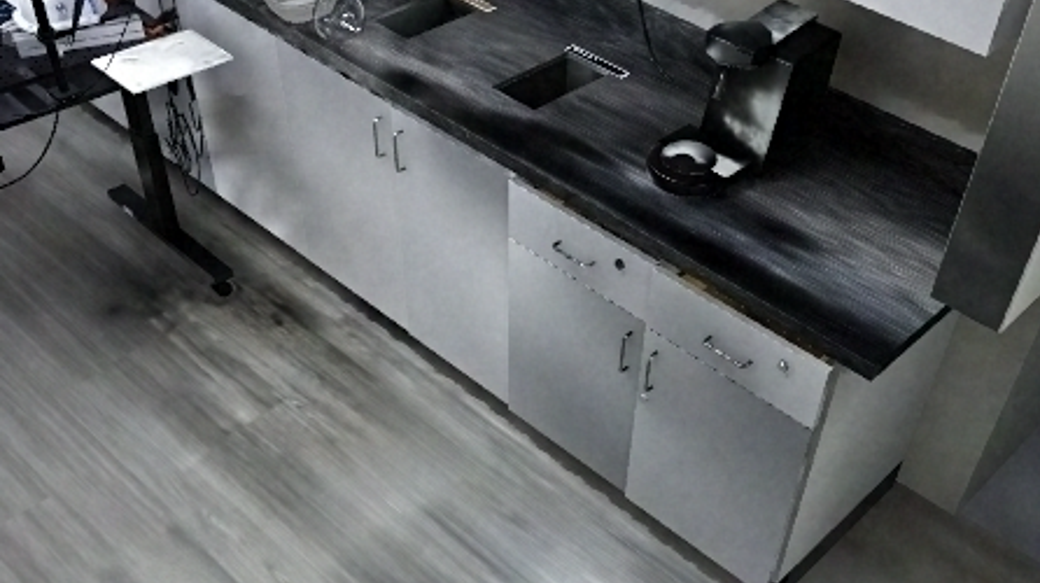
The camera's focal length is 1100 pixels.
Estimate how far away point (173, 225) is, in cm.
334.2
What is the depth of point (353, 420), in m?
2.99
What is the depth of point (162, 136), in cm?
355.7
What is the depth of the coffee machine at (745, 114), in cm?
237.7
